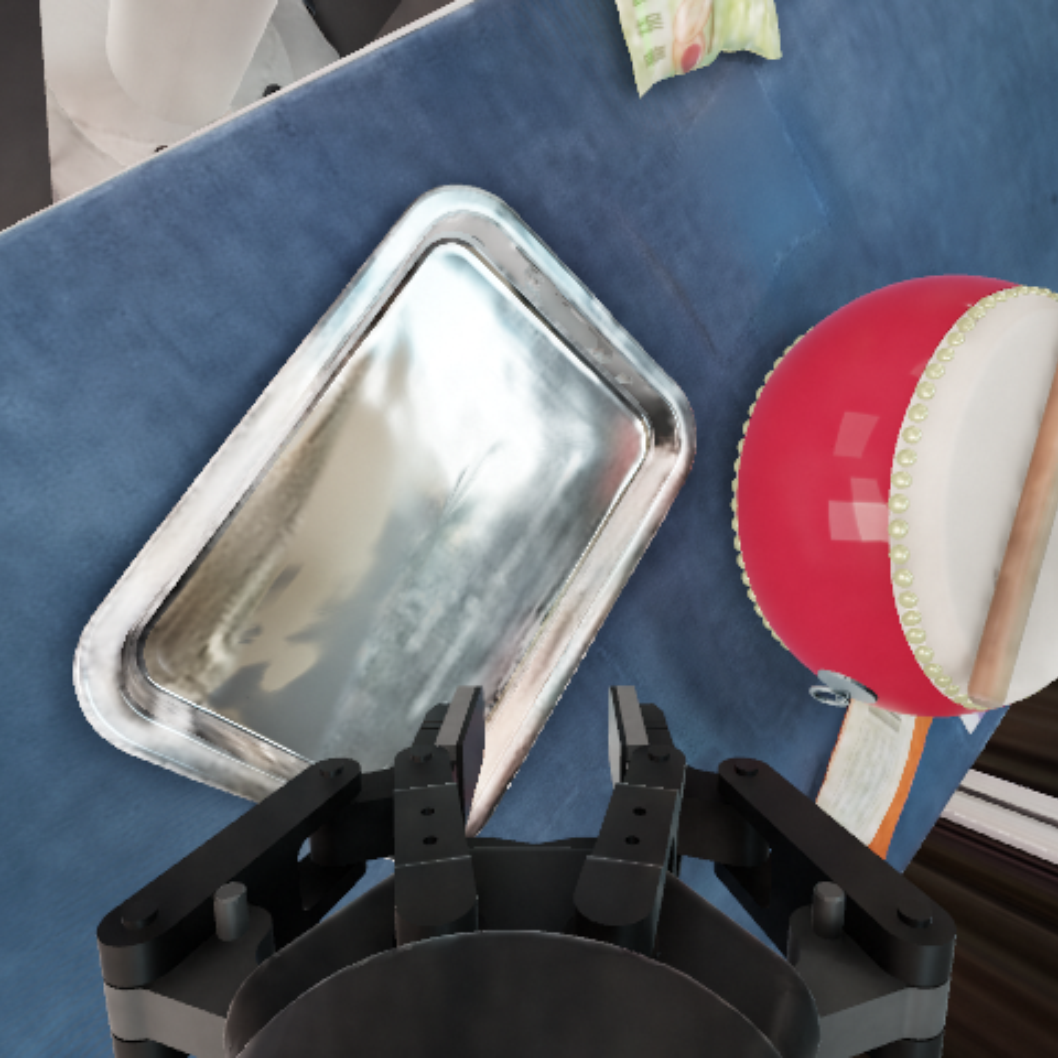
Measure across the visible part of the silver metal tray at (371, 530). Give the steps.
Physical size ≈ 25.0 cm
Edge pixels: (233, 794), (601, 303)
Size in the image = √((601 - 233)² + (794 - 303)²) = 614 px
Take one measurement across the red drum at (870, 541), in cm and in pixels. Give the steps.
Physical size ≈ 21.5 cm
Edge pixels: (836, 705), (926, 278)
Size in the image = √((926 - 836)² + (705 - 278)²) = 436 px
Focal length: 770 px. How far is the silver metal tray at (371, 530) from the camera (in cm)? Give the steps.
Depth = focal length × physical size / size in the image = 770 × 25.0 / 614 = 31.4 cm
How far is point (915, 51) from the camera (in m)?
0.49
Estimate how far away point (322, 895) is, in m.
0.15
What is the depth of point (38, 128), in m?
0.56
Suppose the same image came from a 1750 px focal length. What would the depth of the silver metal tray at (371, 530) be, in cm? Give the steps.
Depth = focal length × physical size / size in the image = 1750 × 25.0 / 614 = 71.3 cm
